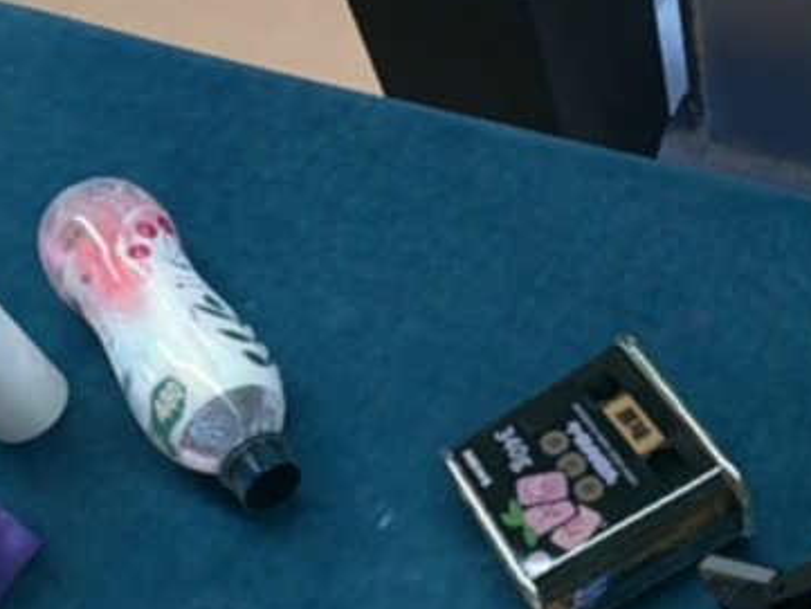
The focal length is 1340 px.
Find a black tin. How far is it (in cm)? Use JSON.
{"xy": [621, 488], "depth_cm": 52.9}
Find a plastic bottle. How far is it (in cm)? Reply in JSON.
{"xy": [176, 320], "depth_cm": 61.3}
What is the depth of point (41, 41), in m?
0.850
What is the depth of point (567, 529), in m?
0.528
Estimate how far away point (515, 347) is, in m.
0.636
